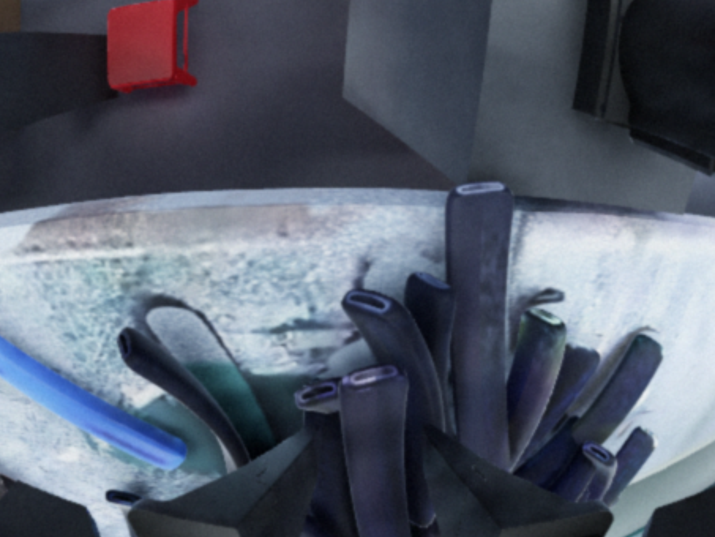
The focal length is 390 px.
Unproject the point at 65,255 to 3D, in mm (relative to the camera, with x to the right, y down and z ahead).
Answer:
(-117, -6, 128)

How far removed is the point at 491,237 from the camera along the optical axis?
0.135 metres

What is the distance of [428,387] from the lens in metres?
0.135

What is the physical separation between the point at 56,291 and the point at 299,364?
0.113 meters

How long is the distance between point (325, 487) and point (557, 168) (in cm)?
16.9

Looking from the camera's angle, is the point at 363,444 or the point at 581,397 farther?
the point at 581,397

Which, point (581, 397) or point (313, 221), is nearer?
point (313, 221)

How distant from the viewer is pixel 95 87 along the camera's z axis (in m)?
0.595

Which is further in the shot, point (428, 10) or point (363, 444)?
point (428, 10)

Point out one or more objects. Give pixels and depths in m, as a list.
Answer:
- blue bar (164, 450): 0.169 m

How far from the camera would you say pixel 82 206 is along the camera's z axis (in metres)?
0.135

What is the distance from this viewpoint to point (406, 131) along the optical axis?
213 mm

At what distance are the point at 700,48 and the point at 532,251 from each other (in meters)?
0.109

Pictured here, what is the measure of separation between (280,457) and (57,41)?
27.95 inches

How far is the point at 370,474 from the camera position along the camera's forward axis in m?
0.150

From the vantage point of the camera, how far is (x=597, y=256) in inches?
6.55

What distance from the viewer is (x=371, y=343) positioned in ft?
0.443

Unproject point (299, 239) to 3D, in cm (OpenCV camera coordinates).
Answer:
(-2.1, -1.1, 14.1)
